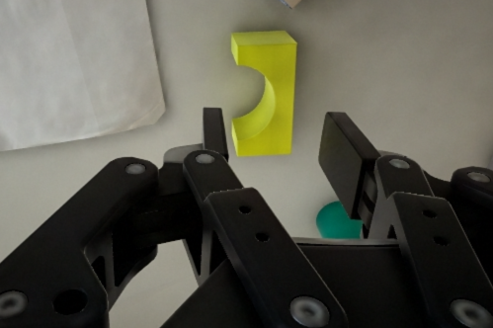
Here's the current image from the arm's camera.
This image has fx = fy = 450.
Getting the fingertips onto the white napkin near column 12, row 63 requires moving 13 centimetres left, 0 centimetres up and 8 centimetres forward.
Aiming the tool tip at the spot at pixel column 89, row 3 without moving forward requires 8 centimetres left and 4 centimetres up.
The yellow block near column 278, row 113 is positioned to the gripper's right.
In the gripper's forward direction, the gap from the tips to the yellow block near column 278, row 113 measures 6 centimetres.
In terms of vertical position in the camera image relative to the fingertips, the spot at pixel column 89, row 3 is further up.
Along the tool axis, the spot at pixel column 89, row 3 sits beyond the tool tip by 8 centimetres.
